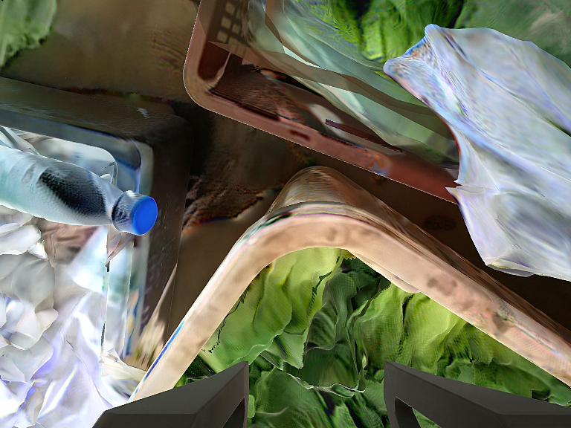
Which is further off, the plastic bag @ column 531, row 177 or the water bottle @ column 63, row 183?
The water bottle
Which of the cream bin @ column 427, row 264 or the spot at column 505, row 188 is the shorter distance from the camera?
The spot at column 505, row 188
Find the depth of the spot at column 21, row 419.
About 449 mm
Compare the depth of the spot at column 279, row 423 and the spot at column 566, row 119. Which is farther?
The spot at column 279, row 423
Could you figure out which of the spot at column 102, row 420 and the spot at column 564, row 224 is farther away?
The spot at column 564, row 224
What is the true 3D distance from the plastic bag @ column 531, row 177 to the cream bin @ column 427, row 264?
About 111 mm
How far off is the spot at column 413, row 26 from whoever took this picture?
About 281 mm
